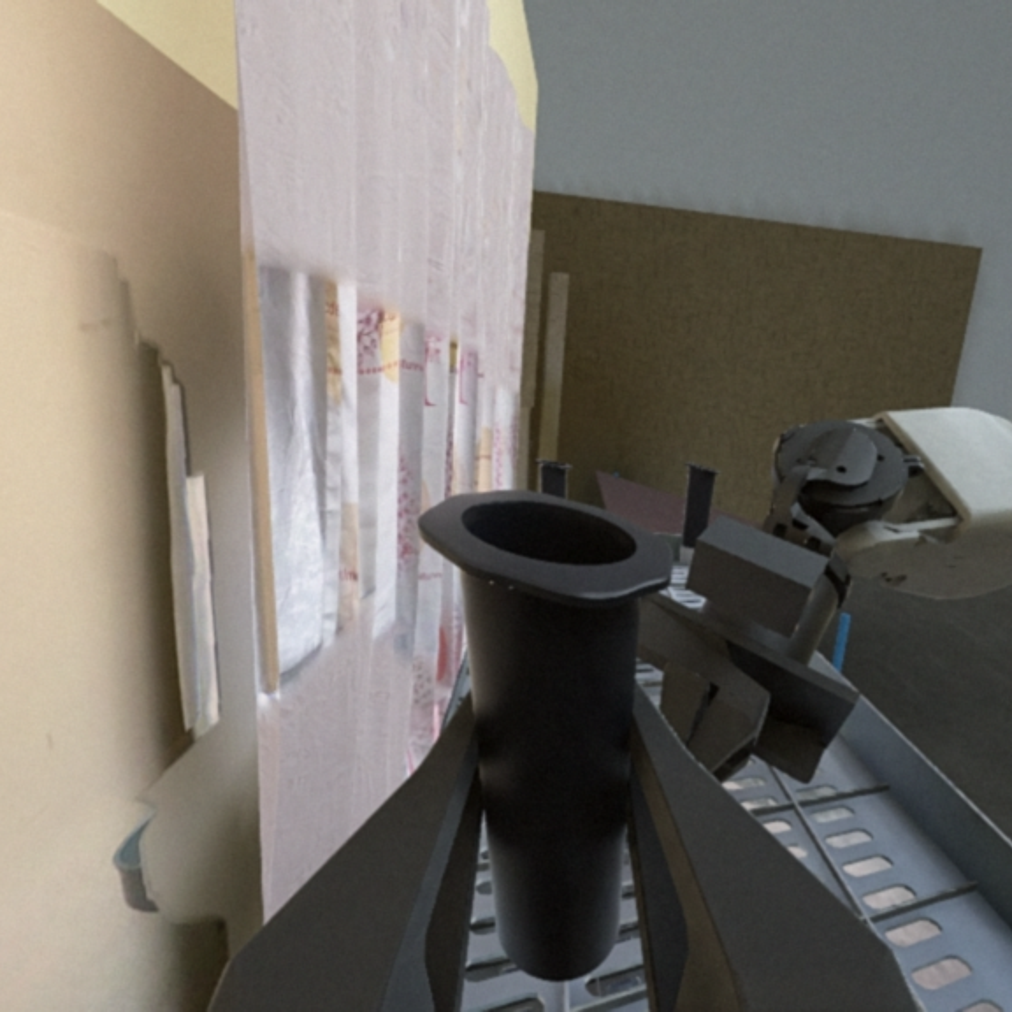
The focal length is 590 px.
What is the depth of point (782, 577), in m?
0.202
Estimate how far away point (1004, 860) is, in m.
0.254
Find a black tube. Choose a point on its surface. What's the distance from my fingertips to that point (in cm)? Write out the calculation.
Where the fingertips would meet: at (552, 696), depth ≈ 14.0 cm
Black tube: at (547, 577), depth ≈ 8.9 cm
Forward = object depth - fingertip depth = 8.9 - 14.0 = -5.1 cm
Right of the fingertips ≈ -0.1 cm
Down from the fingertips ≈ -3.5 cm
Total distance = √(forward² + right² + down²) = √((-5.1)² + (-0.1)² + (-3.5)²) = 6.2 cm
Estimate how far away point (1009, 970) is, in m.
0.230
